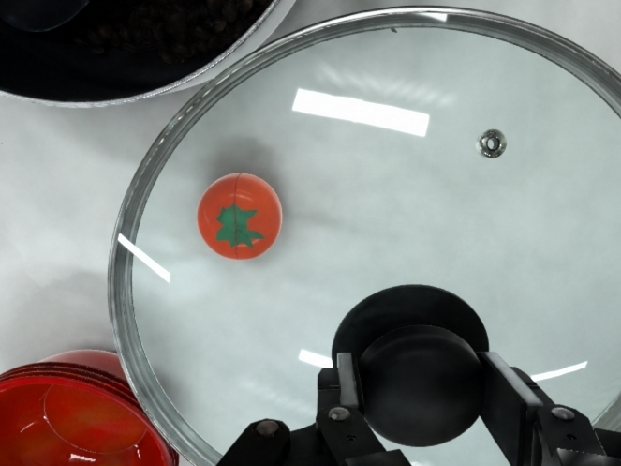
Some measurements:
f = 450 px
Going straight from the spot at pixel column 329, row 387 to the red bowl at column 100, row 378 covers 0.241 m.
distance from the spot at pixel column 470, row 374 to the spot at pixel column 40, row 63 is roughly 0.290 m
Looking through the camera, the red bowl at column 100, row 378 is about 0.317 m away.
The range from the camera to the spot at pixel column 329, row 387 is 0.139 m.
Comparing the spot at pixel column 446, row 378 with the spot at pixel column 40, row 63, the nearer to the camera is the spot at pixel column 446, row 378.
